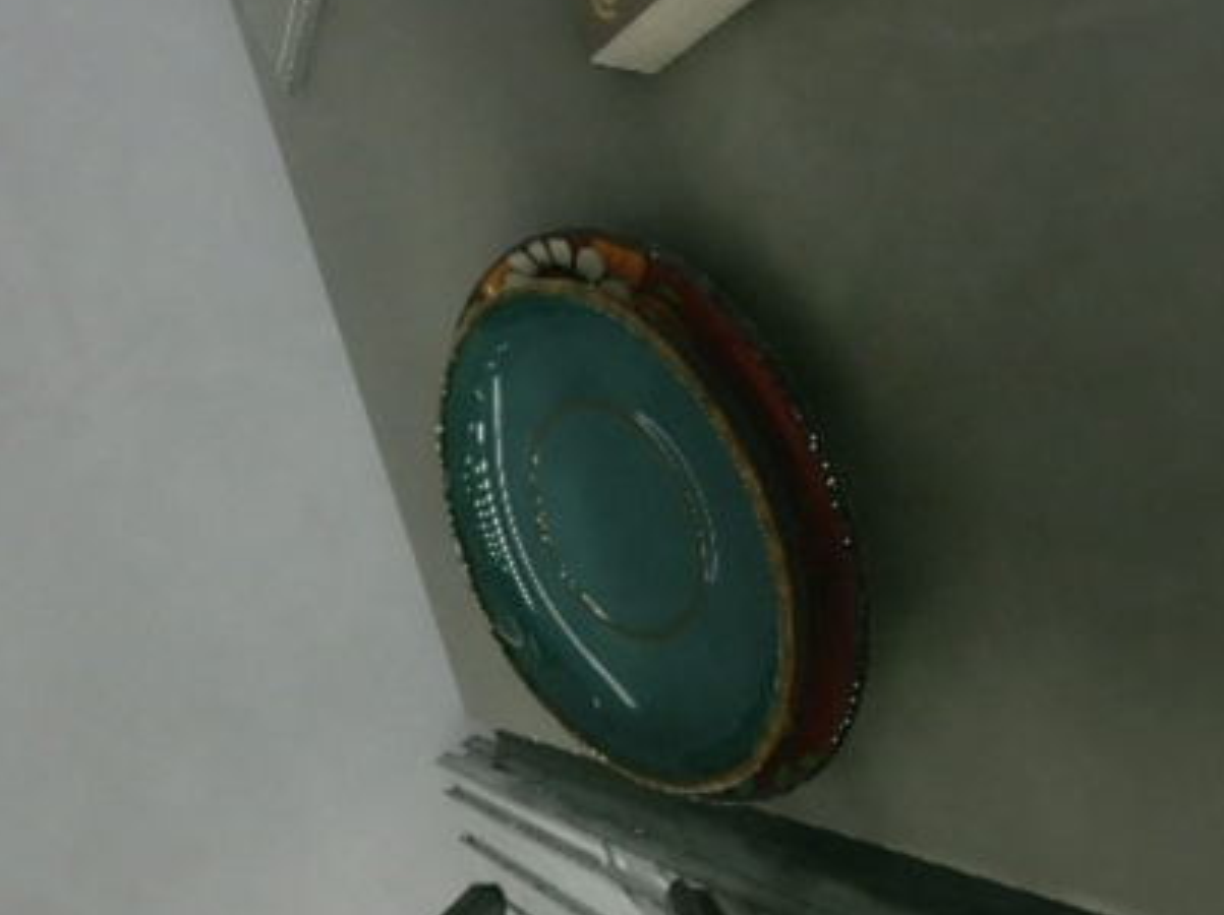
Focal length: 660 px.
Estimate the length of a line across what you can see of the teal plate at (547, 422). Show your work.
Real size ≈ 13.4 cm
Opposite edges: (502, 289), (746, 777)
Apparent size = sqrt((746 - 502)^2 + (777 - 289)^2) = 546 px
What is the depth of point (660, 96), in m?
0.159
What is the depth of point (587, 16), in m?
0.142
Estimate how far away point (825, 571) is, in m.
0.136
